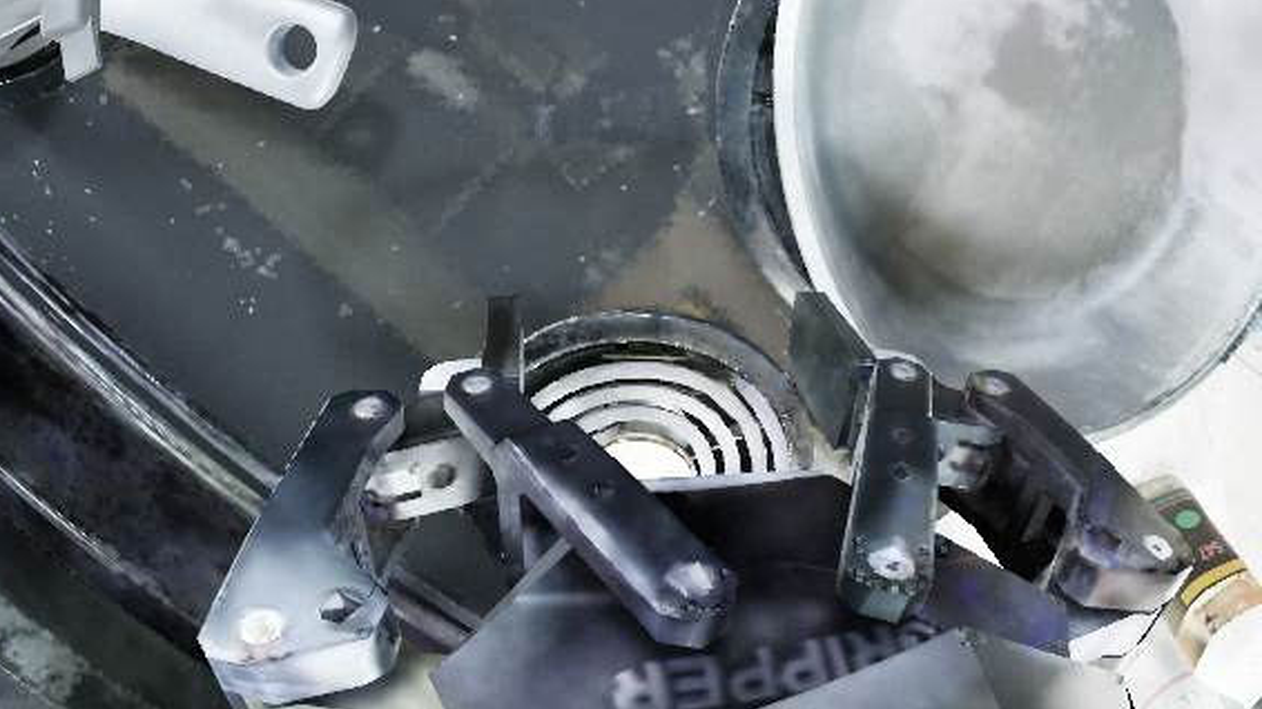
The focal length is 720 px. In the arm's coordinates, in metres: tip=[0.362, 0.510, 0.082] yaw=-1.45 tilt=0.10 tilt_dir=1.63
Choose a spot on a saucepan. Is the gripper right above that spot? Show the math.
Saucepan: pixel (186, 5)
Spot straight below the gripper: (630, 182)
Offset right in the picture ≈ -0.124 m
Offset up in the picture ≈ 0.082 m
Picture right, in the arm's axes = (cos(yaw), sin(yaw)) = (cos(-1.45), sin(-1.45)) = (0.121, -0.993)
Picture up, in the arm's axes = (-sin(yaw), cos(yaw)) = (0.993, 0.121)
Move = offset right * picture right + offset up * picture up = -0.124 * (0.121, -0.993) + 0.082 * (0.993, 0.121) = (0.066, 0.133) m
New position = tip + move = (0.362, 0.510) + (0.066, 0.133) = (0.428, 0.643) m
Distance to move = sqrt(0.066^2 + 0.133^2) = 0.148 m
Lined up (within 0.02 m)? 0.148 >= 0.02, so no
